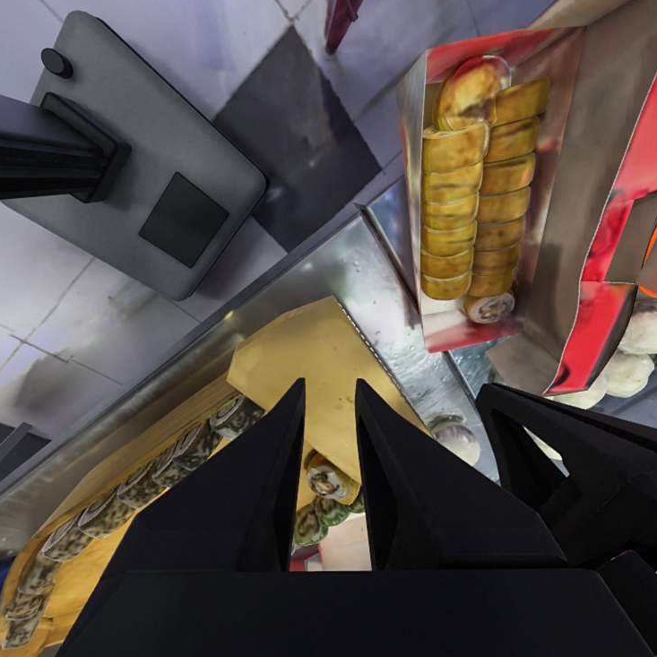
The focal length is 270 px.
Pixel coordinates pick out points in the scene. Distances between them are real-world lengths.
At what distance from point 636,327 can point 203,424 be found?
0.497m

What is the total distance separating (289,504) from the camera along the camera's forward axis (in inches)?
3.43

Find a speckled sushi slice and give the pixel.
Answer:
(37, 583)

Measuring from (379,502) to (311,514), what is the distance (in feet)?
0.907

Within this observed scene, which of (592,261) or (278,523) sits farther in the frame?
(592,261)

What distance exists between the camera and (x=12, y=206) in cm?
67.7

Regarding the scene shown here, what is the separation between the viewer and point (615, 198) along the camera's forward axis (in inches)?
5.28

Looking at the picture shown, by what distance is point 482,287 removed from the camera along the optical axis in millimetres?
248

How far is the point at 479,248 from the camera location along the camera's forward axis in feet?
0.769

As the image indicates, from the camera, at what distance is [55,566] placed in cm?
22.7

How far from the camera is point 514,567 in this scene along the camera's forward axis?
3.9cm

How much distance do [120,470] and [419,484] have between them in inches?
10.46

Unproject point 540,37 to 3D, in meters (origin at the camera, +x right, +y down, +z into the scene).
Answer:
(0.133, -0.180, 0.173)

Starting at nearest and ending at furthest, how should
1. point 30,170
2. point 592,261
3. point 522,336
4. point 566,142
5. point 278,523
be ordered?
point 278,523, point 592,261, point 566,142, point 522,336, point 30,170

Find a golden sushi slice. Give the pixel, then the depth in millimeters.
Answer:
[438, 157], 195 millimeters

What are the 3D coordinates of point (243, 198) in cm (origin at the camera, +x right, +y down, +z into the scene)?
(-23.1, -35.1, 76.1)

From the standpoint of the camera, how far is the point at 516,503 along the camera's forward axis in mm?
46

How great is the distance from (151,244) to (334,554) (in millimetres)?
838

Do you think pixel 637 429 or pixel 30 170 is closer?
pixel 637 429
